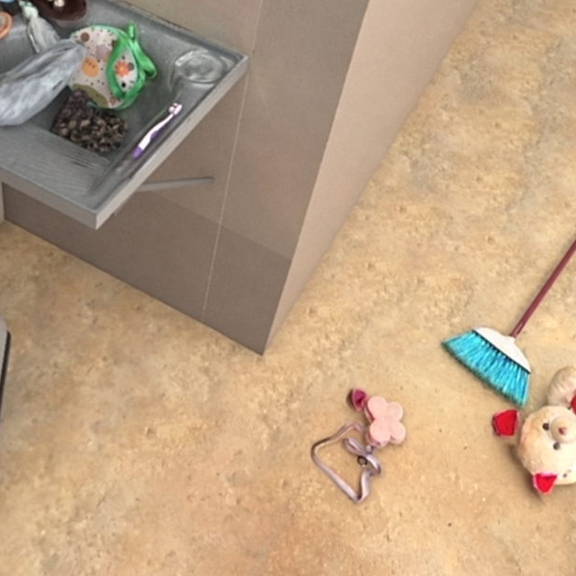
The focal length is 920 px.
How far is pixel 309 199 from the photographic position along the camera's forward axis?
222.8cm

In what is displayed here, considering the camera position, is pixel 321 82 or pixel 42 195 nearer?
pixel 42 195

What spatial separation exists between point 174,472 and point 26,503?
0.392m

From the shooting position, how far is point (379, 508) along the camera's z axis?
2.586 m

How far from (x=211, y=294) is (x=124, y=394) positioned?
1.229 ft

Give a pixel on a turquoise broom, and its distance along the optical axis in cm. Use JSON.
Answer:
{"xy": [482, 361], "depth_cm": 291.5}

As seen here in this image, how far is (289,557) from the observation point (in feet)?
8.042

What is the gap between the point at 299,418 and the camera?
2.688m

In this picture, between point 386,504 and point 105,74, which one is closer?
point 105,74

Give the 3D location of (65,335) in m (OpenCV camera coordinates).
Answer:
(-0.653, 0.142, 2.685)

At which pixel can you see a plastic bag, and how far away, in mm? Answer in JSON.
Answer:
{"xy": [23, 97], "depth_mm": 1848}

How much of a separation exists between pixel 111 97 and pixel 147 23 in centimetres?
18.8

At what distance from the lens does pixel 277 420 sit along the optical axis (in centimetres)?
266.9

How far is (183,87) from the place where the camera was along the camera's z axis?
1944 millimetres

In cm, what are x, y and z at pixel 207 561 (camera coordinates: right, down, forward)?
(-20.7, 68.1, 239.5)

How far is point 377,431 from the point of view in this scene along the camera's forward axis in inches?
105.54

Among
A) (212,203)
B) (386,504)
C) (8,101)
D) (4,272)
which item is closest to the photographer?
(8,101)

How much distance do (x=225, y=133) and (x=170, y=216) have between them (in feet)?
1.308

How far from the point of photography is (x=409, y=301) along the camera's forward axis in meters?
3.024
